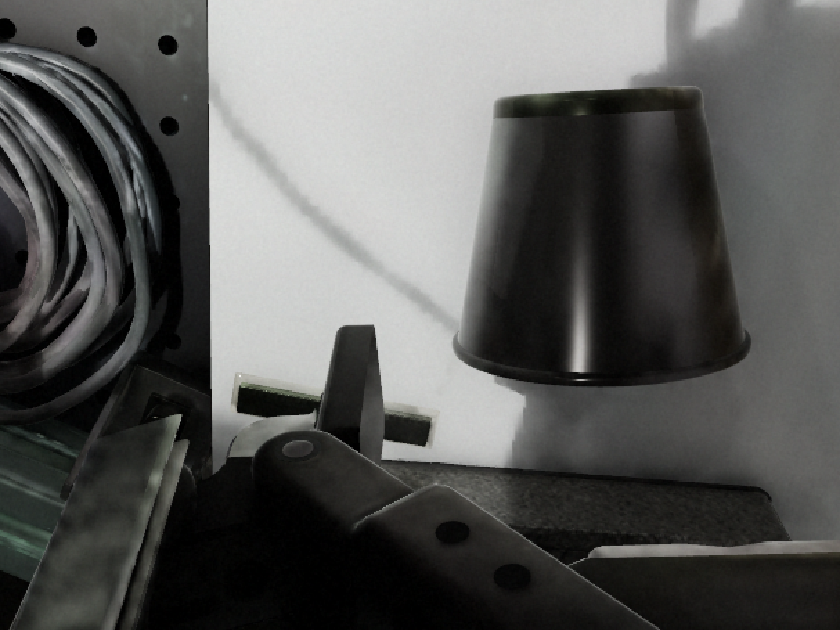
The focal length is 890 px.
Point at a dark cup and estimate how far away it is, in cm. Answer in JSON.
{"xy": [574, 218], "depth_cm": 18.7}
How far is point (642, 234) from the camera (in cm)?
18.6
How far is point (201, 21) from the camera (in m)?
0.273
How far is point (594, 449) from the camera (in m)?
0.272
